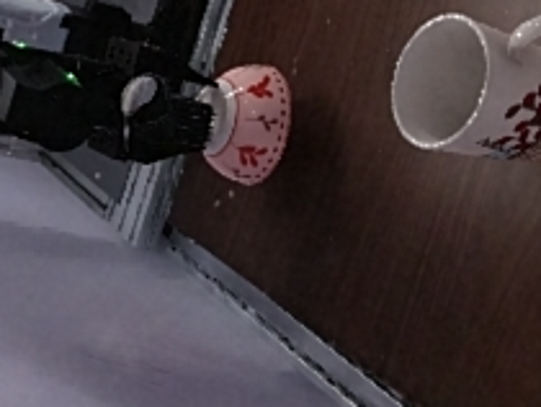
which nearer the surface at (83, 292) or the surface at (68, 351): The surface at (68, 351).
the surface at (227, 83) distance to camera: 109.6 centimeters.
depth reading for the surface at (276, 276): 115.0 centimeters.
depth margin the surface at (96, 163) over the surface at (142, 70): 43.5 centimeters.
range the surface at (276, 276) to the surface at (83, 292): 19.4 centimeters.
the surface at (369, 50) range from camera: 108.8 centimeters.
